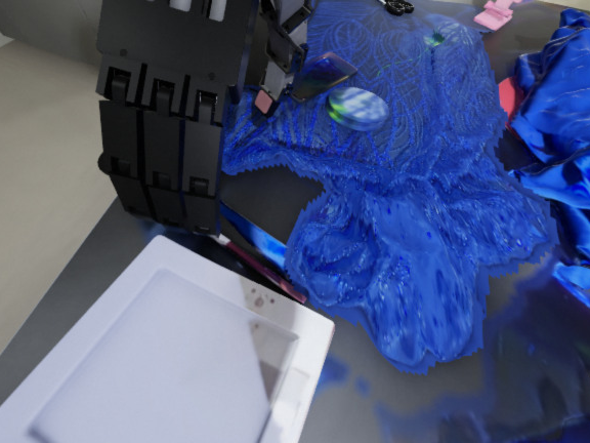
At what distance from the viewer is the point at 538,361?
0.284m

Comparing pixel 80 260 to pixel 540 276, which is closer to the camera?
pixel 80 260

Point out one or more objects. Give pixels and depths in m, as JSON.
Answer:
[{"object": "dark red pen", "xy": [248, 257], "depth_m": 0.285}, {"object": "flat red panel", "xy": [509, 93], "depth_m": 0.529}, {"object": "round spool", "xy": [353, 107], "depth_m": 0.421}]

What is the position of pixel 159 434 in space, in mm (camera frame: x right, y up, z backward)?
(-85, -131, -142)

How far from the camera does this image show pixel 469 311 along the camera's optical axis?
0.832ft

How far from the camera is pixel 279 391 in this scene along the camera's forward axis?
0.525 ft

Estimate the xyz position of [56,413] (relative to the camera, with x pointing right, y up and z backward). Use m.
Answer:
(-0.149, -0.120, -0.140)

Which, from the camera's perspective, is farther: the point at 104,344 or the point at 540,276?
the point at 540,276

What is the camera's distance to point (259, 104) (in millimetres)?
307

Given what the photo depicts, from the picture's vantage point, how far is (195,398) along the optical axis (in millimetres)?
153

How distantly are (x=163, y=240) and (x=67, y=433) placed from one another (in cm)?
13.0

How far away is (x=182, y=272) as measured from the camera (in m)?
0.188

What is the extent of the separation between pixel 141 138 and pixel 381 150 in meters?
0.351

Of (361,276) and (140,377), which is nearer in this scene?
(140,377)

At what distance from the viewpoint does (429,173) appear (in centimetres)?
36.5

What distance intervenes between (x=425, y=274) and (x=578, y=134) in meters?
0.414

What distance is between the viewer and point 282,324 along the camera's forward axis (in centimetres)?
18.0

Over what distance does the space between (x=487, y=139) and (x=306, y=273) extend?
15.80 inches
